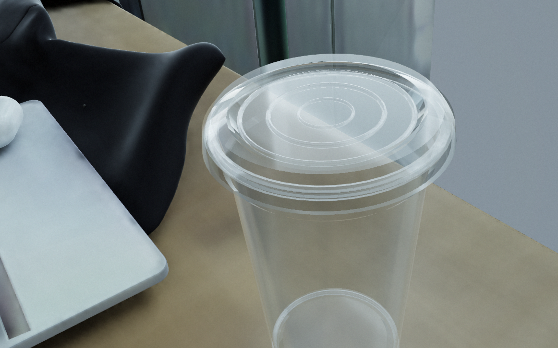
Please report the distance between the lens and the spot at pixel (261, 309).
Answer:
29.1 cm
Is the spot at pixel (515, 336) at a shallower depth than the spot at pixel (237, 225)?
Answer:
Yes
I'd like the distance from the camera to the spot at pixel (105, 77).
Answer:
42.2 cm
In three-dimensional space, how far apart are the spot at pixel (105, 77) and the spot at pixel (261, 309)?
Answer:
21.4 cm
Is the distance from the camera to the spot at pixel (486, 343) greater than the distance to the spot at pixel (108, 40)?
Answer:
No
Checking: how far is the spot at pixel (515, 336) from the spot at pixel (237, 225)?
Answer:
14.9 cm
